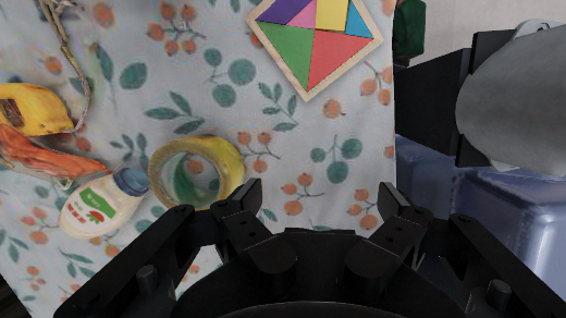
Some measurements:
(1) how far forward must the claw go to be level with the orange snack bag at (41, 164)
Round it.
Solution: About 0.10m.
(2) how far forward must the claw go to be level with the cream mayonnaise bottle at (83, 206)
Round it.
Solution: About 0.10m.
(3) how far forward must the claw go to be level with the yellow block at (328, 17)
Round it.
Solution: About 0.13m.
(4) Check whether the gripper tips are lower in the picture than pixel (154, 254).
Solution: No.
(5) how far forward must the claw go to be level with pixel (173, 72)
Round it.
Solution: About 0.14m.
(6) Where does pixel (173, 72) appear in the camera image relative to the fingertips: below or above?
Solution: Above.
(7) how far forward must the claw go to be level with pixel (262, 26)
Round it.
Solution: About 0.13m.
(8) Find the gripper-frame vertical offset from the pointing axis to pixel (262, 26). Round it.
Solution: Up: 0.15m.
